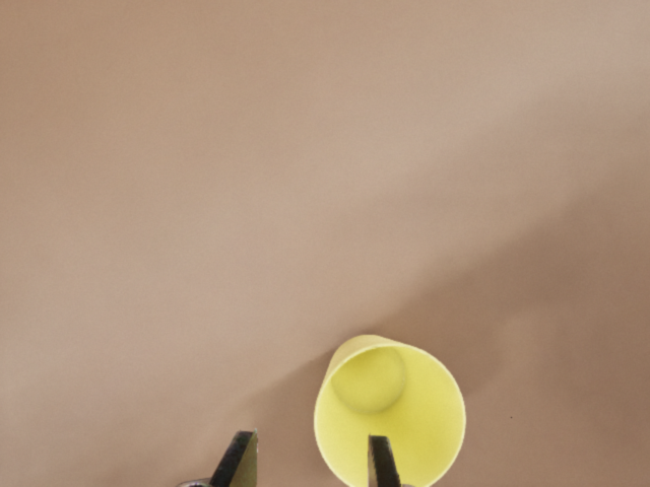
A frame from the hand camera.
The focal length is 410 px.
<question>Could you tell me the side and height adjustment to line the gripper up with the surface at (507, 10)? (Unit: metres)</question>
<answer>Right 0.135 m; up 0.253 m.</answer>
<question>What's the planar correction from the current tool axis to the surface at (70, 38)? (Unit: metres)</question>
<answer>Left 0.182 m; up 0.227 m.</answer>
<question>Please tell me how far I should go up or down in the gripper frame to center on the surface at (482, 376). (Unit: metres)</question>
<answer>Down 0.015 m.</answer>
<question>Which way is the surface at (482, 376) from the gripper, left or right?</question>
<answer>Right.</answer>
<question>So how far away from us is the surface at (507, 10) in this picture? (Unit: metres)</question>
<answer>0.304 m.</answer>
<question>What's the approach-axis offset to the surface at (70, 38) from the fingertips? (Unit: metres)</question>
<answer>0.141 m.</answer>
